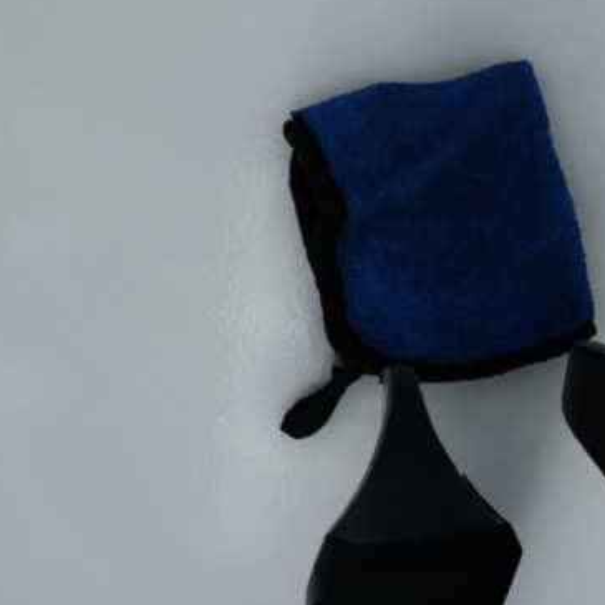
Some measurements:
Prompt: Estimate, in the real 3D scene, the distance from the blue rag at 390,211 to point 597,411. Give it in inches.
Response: approx. 4 inches

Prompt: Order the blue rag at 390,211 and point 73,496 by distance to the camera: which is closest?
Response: the blue rag at 390,211

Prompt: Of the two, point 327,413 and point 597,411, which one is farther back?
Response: point 327,413

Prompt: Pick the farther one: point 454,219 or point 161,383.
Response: point 161,383

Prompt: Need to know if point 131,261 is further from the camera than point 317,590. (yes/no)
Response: yes

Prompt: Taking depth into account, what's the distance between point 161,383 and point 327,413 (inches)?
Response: approx. 3 inches

